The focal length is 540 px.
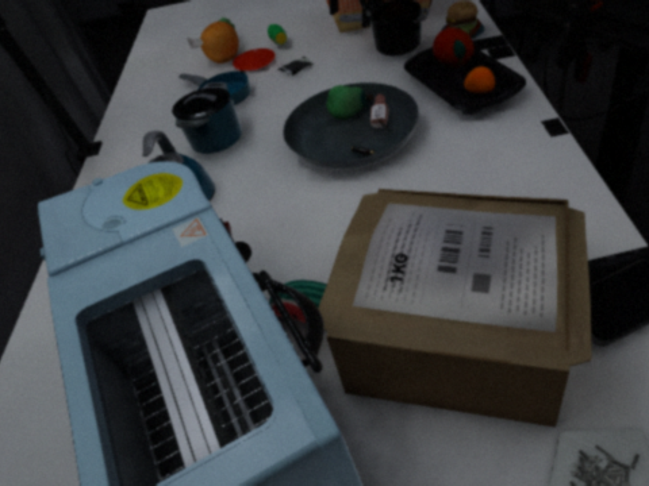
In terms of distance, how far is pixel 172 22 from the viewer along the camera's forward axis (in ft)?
5.163

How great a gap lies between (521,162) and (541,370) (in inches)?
18.17

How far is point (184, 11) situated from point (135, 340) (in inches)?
51.35

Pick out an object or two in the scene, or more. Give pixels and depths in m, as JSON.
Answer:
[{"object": "brown cardboard box", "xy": [473, 317], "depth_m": 0.539}, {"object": "green plush toy", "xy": [352, 103], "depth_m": 1.008}, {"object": "large red plush tomato", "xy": [448, 41], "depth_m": 1.036}, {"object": "dark grey plate", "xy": [325, 143], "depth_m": 0.993}, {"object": "teal pot", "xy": [221, 124], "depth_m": 1.014}]

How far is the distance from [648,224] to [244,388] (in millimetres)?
1566

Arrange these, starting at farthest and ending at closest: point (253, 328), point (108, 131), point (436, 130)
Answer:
point (108, 131), point (436, 130), point (253, 328)

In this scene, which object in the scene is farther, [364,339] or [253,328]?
[364,339]

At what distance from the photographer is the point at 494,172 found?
2.796 ft

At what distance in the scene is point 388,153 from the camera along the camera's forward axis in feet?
2.961

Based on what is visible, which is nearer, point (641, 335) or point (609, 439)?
point (609, 439)

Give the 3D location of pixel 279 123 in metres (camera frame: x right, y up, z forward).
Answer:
(-0.089, 0.240, 1.084)

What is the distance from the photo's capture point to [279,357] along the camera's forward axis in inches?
17.53

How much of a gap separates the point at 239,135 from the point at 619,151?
960mm

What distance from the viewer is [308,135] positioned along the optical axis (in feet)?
3.351

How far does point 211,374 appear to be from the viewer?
0.637 metres

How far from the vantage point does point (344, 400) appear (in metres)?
0.631

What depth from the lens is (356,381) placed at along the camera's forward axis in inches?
23.85

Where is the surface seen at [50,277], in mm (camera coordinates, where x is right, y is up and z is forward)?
(-278, -35, 570)
